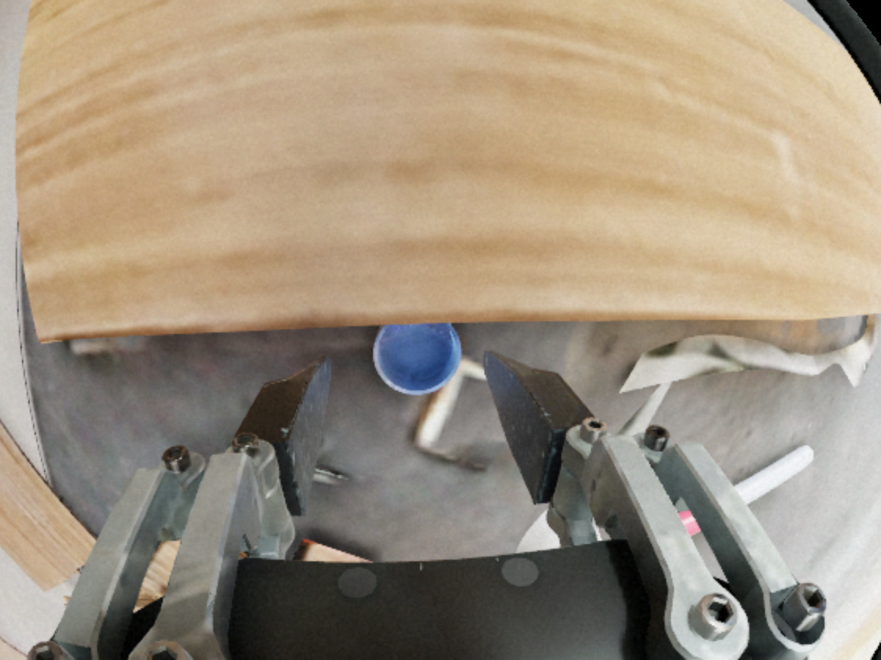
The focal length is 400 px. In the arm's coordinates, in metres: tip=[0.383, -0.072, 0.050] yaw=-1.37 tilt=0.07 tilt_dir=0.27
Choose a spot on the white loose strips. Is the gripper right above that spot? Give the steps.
White loose strips: at (753, 358)
Spot straight below the gripper: (405, 345)
Gap right in the image ≈ 0.175 m
Gap up in the image ≈ -0.006 m
Image right, in the arm's axes = (cos(yaw), sin(yaw)) = (cos(-1.37), sin(-1.37)) = (0.199, -0.980)
Image up, in the arm's axes = (-sin(yaw), cos(yaw)) = (0.980, 0.199)
Move = gap right · image right + gap up · image up = 0.175 · (0.199, -0.980) + (-0.006) · (0.980, 0.199) = (0.029, -0.173) m
Goal = tip + move = (0.383, -0.072) + (0.029, -0.173) = (0.412, -0.245) m
Distance to move = √(0.029² + (-0.173)²) = 0.175 m
Lined up (within 0.02 m)? 0.175 ≥ 0.02, so no
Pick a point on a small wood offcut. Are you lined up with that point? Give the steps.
Small wood offcut: at (10, 551)
Spot straight below the gripper: (405, 345)
Gap right in the image ≈ -0.336 m
Gap up in the image ≈ -0.160 m
Image right, in the arm's axes = (cos(yaw), sin(yaw)) = (cos(-1.37), sin(-1.37)) = (0.199, -0.980)
Image up, in the arm's axes = (-sin(yaw), cos(yaw)) = (0.980, 0.199)
Move = gap right · image right + gap up · image up = -0.336 · (0.199, -0.980) + (-0.160) · (0.980, 0.199) = (-0.224, 0.297) m
Goal = tip + move = (0.383, -0.072) + (-0.224, 0.297) = (0.159, 0.225) m
Distance to move = √((-0.224)² + 0.297²) = 0.372 m
Lined up (within 0.02 m)? 0.372 ≥ 0.02, so no
